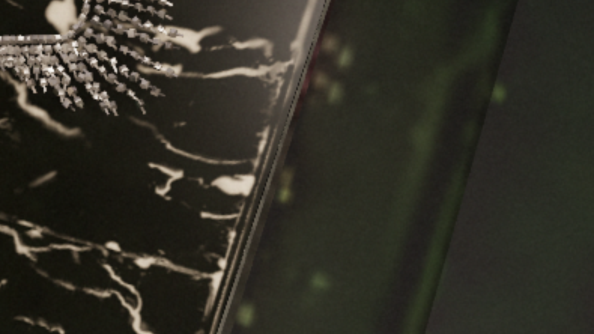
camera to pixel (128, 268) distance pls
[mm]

850

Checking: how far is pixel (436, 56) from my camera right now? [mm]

882

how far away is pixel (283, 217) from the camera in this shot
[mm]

857

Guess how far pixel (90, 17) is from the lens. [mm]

888

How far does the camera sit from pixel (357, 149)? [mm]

868

